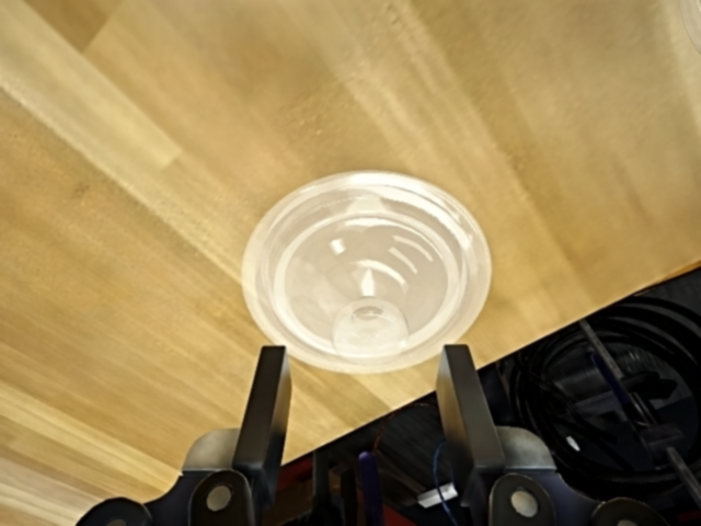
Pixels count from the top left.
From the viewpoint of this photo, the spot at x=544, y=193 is 136 millimeters away.
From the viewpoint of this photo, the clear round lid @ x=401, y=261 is 129 millimeters away.
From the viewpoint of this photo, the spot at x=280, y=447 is 104 millimeters away.
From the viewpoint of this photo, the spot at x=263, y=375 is 104 millimeters away.
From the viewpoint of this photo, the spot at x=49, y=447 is 217 millimeters away.
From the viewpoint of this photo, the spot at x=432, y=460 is 1570 millimeters away.
